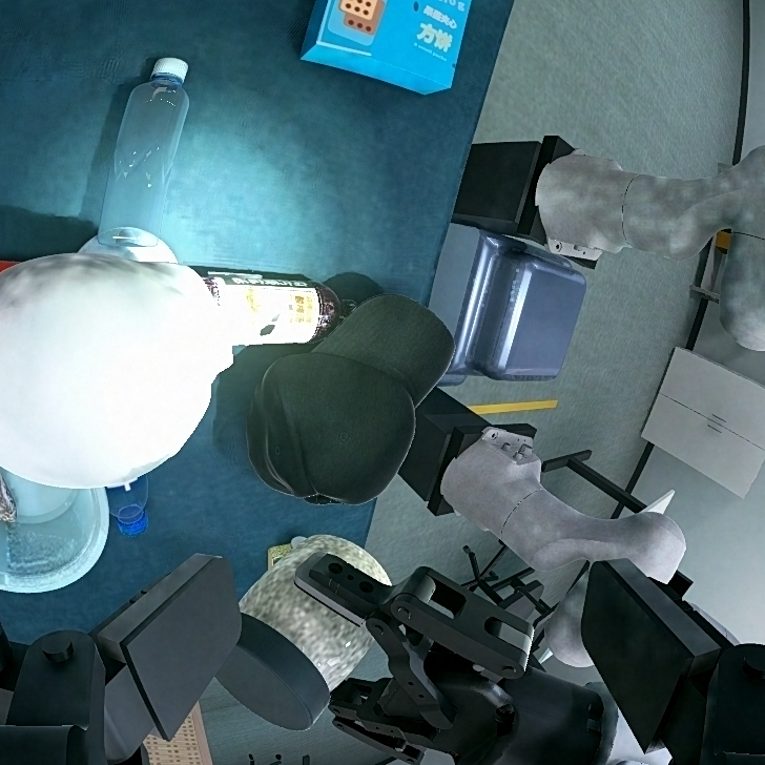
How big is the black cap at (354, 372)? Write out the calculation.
Actual span ≈ 22.4 cm
Opposite edges: (295, 496), (392, 293)
Span in the image = sqrt((392 - 295)^2 + (496 - 293)^2) = 225 px
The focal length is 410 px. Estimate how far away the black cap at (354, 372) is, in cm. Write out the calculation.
Distance from the camera = focal length * actual span / span in the image = 410 * 22.4 / 225 = 40.8 cm
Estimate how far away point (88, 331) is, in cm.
12.9
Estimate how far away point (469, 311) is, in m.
0.670
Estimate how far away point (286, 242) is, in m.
0.393
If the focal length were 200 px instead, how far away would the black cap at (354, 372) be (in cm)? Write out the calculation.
Distance from the camera = focal length * actual span / span in the image = 200 * 22.4 / 225 = 19.9 cm
